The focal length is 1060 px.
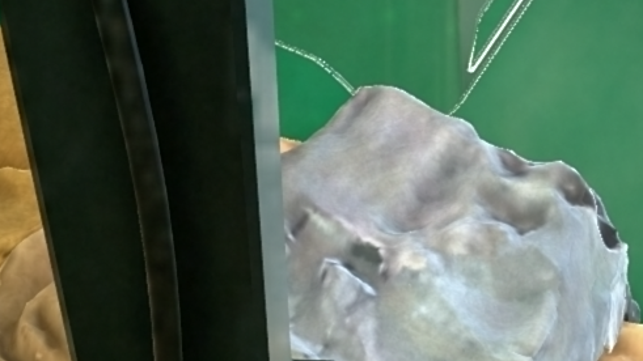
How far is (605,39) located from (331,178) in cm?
21.8

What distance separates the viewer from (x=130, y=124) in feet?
0.538

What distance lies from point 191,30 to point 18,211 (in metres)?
0.327

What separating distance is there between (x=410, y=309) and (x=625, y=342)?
0.101 m

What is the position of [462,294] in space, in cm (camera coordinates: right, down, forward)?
(5.1, 4.2, 38.3)

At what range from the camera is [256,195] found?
0.181 m

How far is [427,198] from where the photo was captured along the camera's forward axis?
41.9 centimetres

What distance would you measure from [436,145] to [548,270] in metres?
0.070

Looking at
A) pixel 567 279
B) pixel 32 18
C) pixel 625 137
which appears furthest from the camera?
pixel 625 137

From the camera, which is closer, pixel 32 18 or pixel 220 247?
pixel 32 18

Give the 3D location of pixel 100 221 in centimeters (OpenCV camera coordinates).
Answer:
(-3.8, 0.7, 18.4)

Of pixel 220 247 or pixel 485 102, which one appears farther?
pixel 485 102

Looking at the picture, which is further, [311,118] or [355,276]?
[311,118]

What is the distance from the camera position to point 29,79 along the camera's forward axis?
170 millimetres

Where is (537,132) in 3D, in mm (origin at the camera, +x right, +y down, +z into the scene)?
(107, -24, 524)

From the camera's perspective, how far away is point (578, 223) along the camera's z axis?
401 millimetres

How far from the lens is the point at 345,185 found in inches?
16.35

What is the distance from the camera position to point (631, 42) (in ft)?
1.831

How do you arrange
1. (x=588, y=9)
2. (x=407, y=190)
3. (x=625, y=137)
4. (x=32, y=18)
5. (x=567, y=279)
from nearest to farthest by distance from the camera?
(x=32, y=18) < (x=567, y=279) < (x=407, y=190) < (x=625, y=137) < (x=588, y=9)

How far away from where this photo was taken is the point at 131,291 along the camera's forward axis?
0.631 ft

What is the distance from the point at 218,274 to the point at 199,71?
1.59 inches

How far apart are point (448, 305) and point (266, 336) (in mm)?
189

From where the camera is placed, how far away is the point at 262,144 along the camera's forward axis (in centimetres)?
18.5
